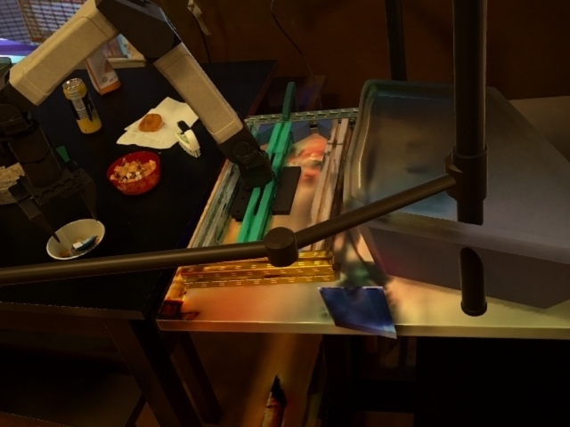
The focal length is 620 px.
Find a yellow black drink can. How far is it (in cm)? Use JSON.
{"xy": [80, 98], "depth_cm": 158.3}
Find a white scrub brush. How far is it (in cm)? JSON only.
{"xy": [190, 138], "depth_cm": 144.4}
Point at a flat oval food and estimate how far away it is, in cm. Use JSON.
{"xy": [148, 124], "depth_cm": 161.3}
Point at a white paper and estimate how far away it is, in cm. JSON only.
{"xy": [178, 110], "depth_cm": 166.0}
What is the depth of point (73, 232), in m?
1.253
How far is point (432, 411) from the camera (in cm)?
143.5
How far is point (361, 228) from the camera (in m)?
0.934
